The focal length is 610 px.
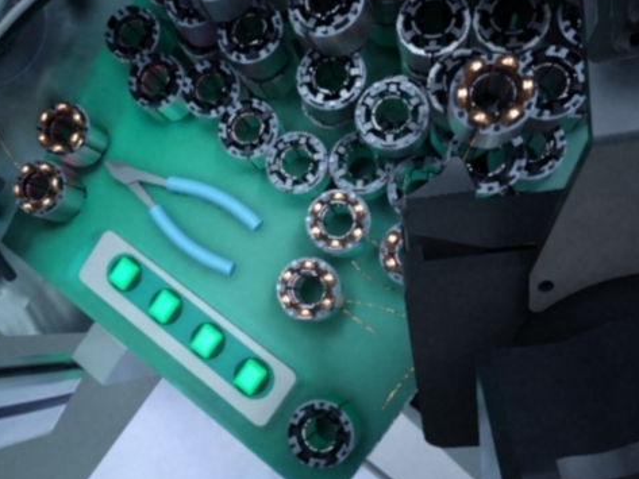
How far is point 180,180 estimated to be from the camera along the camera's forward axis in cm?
39.6

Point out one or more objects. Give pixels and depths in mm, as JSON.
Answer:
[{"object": "green button strip", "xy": [173, 332], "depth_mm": 383}, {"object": "copper wound stator", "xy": [334, 300], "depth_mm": 345}]

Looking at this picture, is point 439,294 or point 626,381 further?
point 439,294

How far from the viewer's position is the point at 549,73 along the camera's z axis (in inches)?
12.77

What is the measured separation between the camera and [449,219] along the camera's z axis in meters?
0.16

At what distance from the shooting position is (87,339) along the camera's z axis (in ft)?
1.67

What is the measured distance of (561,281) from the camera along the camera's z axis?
0.14 meters

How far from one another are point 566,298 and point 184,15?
0.29m

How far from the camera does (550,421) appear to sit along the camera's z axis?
111 mm

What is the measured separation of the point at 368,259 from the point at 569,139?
0.14 meters

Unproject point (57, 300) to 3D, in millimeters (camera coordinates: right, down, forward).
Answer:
(-202, 47, 457)

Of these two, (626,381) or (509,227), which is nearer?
(626,381)

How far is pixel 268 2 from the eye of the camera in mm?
354

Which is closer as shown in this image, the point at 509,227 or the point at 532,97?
the point at 509,227

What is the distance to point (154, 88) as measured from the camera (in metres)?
0.40

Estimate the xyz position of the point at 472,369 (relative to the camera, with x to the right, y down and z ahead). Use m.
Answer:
(0.039, 0.034, 0.160)

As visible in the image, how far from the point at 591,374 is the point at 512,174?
0.21 metres

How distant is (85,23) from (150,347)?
24.4 centimetres
